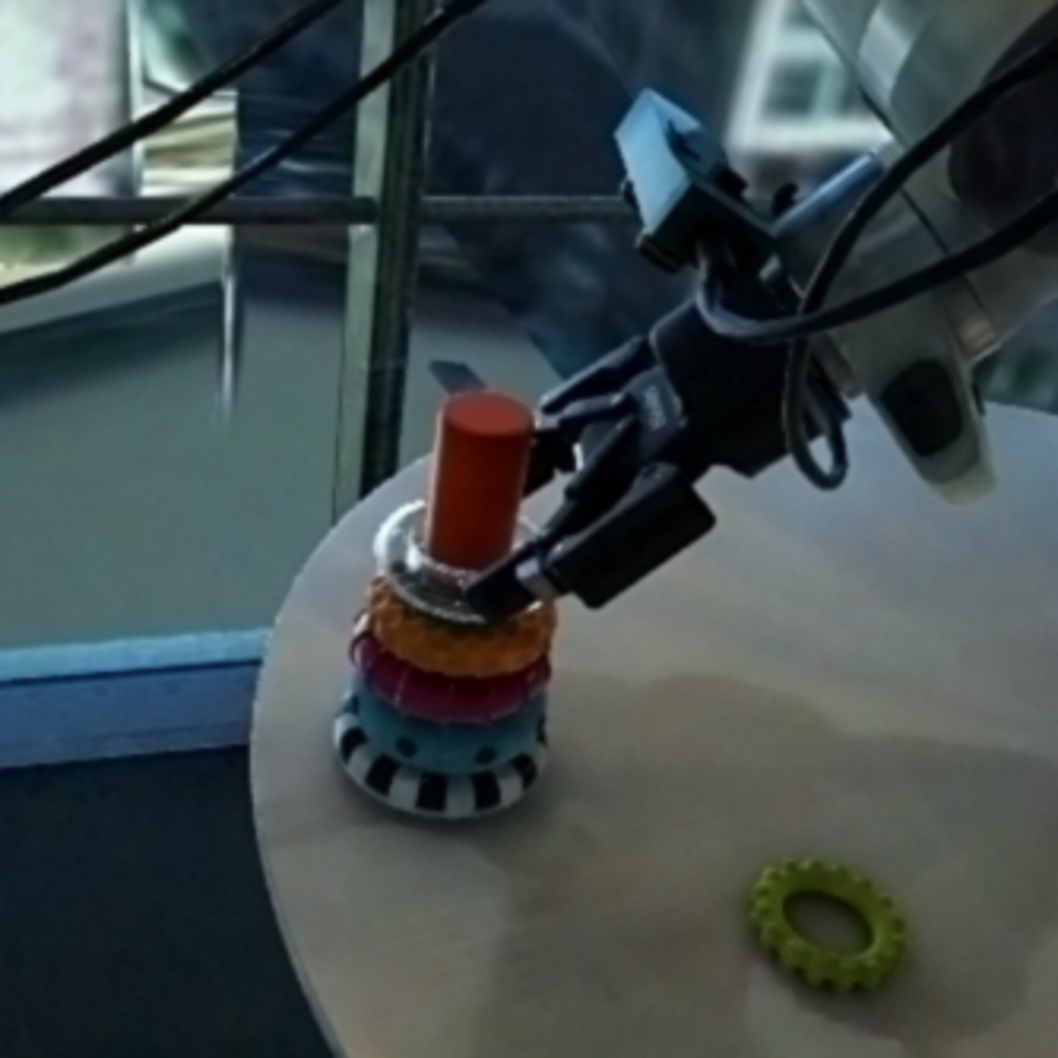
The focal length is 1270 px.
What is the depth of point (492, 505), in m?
0.533
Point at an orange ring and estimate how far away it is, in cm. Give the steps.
Pixel: (521, 641)
Edge pixels: (368, 617), (547, 647)
Size in the image = √((547 - 368)² + (647 - 617)²) = 181 px
True size ≈ 8.2 cm
Distance = focal length × true size / size in the image = 1270 × 8.2 / 181 = 57.5 cm
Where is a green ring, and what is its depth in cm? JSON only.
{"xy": [875, 913], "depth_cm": 56.7}
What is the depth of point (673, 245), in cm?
40.8
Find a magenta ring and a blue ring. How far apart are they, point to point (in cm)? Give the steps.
Magenta ring: at (413, 685), depth ≈ 56.6 cm
Blue ring: at (451, 755), depth ≈ 58.0 cm
Offset in the image plane ≈ 3.7 cm
Depth offset = 58.0 - 56.6 = 1.4 cm
Distance = √(offset in the image plane² + depth offset²) = √(3.7² + 1.4²) = 4.0 cm
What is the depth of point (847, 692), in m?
0.712
